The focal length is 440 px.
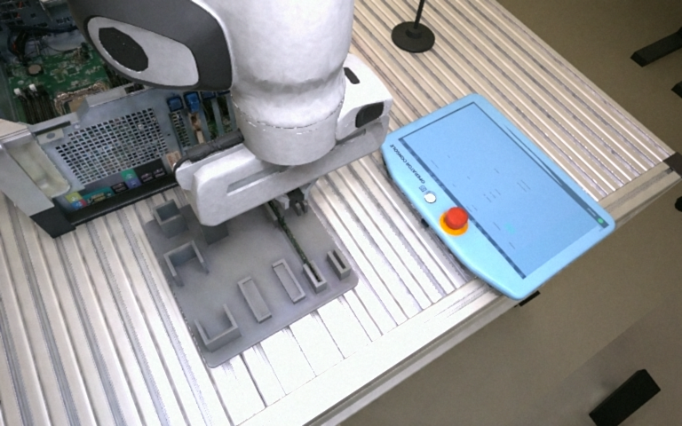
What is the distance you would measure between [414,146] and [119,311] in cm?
45.6

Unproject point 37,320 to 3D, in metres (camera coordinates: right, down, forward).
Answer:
(-0.359, 0.128, 0.517)

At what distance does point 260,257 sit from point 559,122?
0.554 meters

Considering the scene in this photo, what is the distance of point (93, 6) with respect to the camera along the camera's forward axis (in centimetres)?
24.7

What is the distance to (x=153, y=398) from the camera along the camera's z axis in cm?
49.5

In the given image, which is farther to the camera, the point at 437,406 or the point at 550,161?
the point at 437,406

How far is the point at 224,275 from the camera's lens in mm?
556

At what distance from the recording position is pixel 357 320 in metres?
0.558

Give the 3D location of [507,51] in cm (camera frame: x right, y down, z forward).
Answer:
(31.9, -31.1, 83.7)

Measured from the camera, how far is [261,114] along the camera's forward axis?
30.7cm

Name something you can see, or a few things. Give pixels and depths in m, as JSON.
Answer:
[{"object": "teach pendant", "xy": [441, 167], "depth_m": 0.635}, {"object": "ram", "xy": [273, 209], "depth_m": 0.586}]

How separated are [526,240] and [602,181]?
21.8 cm

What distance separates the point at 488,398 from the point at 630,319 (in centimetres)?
52.2

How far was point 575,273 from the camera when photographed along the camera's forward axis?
1.370m

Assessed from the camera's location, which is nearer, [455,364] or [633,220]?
[455,364]

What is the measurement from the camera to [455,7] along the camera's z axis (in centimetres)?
89.6

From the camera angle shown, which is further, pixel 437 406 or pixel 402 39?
pixel 437 406

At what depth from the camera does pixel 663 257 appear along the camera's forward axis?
4.674 feet
